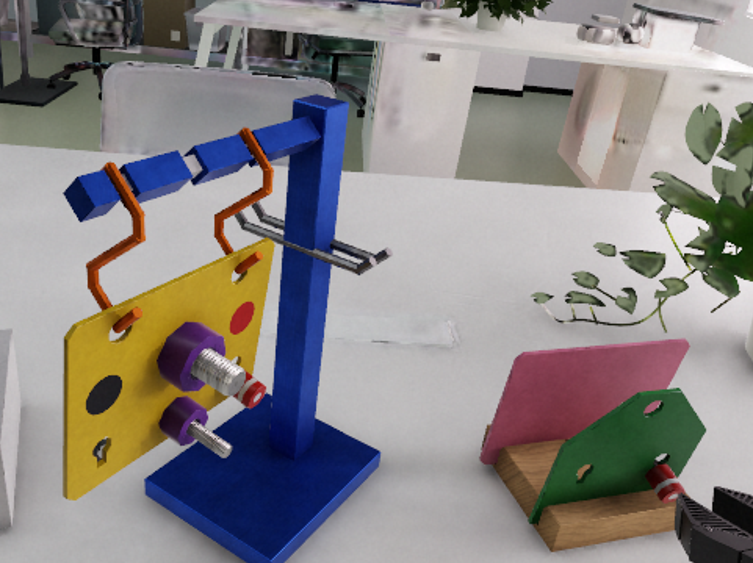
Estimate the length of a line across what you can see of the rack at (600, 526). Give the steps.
Real span ≈ 3.4 cm
Opposite edges: (601, 497), (609, 540)
Apparent span = √((609 - 601)² + (540 - 497)²) = 44 px
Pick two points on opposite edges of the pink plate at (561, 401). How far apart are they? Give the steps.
Real span ≈ 18.2 cm
Opposite edges: (494, 412), (690, 346)
Apparent span = √((690 - 494)² + (412 - 346)²) = 207 px
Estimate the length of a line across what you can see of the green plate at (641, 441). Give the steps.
Real span ≈ 15.6 cm
Opposite edges: (527, 521), (694, 410)
Apparent span = √((694 - 527)² + (521 - 410)²) = 201 px
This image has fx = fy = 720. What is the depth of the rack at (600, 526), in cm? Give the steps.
Depth = focal length × real span / apparent span = 720 × 3.4 / 44 = 55.6 cm
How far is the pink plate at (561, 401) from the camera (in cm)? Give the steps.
Depth = focal length × real span / apparent span = 720 × 18.2 / 207 = 63.3 cm
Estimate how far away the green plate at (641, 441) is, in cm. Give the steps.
Depth = focal length × real span / apparent span = 720 × 15.6 / 201 = 55.9 cm
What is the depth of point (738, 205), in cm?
77.7
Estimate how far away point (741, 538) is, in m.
0.471
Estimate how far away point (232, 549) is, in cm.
53.6
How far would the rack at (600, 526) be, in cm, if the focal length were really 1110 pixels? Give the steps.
Depth = focal length × real span / apparent span = 1110 × 3.4 / 44 = 85.8 cm
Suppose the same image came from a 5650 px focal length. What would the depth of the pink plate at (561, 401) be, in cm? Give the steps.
Depth = focal length × real span / apparent span = 5650 × 18.2 / 207 = 496.8 cm
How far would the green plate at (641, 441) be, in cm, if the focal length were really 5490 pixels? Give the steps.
Depth = focal length × real span / apparent span = 5490 × 15.6 / 201 = 426.1 cm
